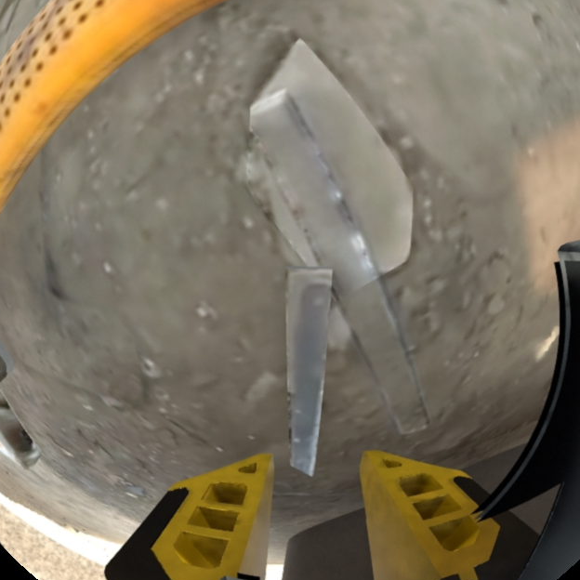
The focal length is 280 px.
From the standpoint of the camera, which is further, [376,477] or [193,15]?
[376,477]

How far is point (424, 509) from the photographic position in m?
0.056

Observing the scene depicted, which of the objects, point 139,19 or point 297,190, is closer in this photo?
point 139,19

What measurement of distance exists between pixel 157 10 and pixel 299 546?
28.5 centimetres

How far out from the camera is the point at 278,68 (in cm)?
4.9

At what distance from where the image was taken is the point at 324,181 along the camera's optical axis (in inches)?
2.39

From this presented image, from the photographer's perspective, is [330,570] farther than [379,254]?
Yes

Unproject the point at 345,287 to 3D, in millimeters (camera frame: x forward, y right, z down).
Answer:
(72, 14, -1)

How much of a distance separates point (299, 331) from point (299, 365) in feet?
0.042

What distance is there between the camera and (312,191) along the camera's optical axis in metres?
0.062

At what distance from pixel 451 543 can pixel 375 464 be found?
0.122 feet

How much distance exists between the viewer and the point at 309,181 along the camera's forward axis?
0.061m

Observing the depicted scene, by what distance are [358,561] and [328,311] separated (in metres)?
0.166

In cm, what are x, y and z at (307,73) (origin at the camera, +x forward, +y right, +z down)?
(4.9, 0.4, -4.8)

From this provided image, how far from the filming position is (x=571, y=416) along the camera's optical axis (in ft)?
0.030

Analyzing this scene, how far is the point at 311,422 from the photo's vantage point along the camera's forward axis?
0.315 feet

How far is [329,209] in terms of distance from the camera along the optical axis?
0.209ft
